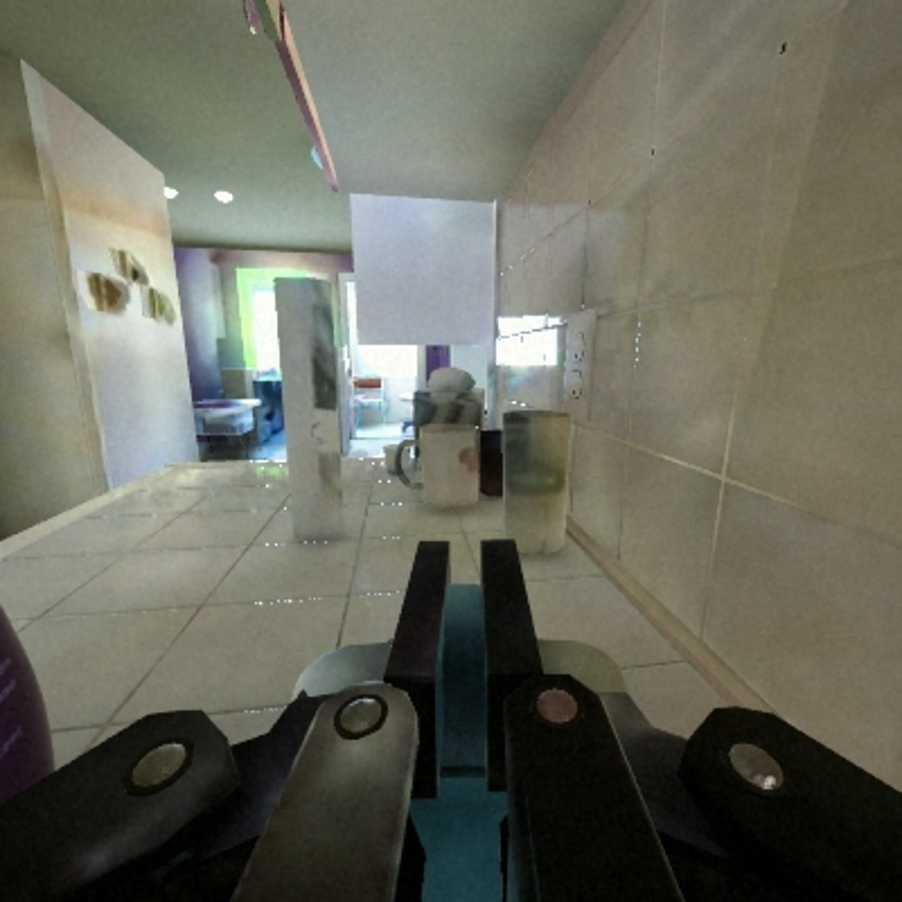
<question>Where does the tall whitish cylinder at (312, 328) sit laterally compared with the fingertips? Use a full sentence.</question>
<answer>The sideways correction needed to align the end effector with the tall whitish cylinder at (312, 328) is 0.149 metres to the left.</answer>
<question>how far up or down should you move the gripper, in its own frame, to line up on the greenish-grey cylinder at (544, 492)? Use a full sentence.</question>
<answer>The gripper's vertical error to the greenish-grey cylinder at (544, 492), expressed in its own frame, is 0.101 metres down.</answer>
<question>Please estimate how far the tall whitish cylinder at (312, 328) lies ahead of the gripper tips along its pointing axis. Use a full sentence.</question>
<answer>Depth-wise, along the approach, the tall whitish cylinder at (312, 328) lies in front of the fingers by 0.351 metres.</answer>
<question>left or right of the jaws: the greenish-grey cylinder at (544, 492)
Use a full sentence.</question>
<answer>Relative to the gripper, the greenish-grey cylinder at (544, 492) is on the right.</answer>
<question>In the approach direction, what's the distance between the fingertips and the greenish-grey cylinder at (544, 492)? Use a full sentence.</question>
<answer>The greenish-grey cylinder at (544, 492) lies ahead of the gripper tips, along the gripper axis, by 0.304 metres.</answer>
